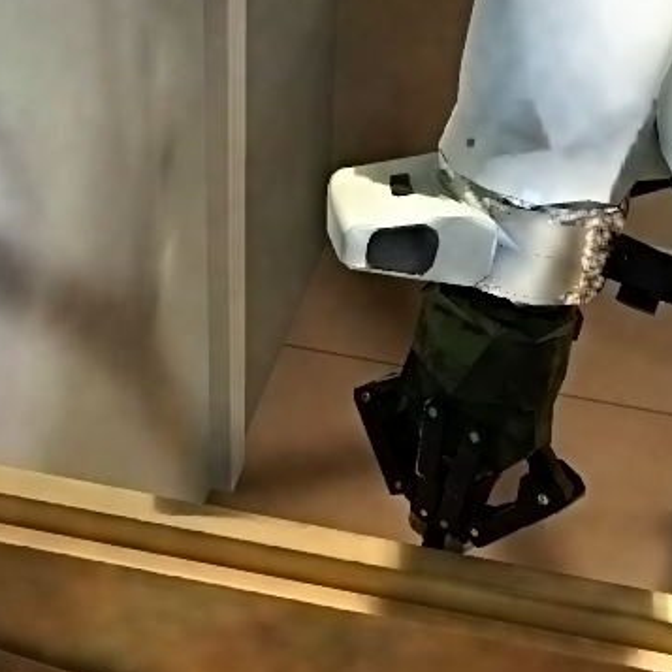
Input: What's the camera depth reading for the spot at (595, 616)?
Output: about 0.81 meters
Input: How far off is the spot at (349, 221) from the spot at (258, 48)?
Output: about 1.20 meters
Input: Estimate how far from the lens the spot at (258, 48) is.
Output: about 1.89 meters
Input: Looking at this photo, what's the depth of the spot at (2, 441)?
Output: about 1.34 meters
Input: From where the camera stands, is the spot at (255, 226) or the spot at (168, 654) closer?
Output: the spot at (168, 654)
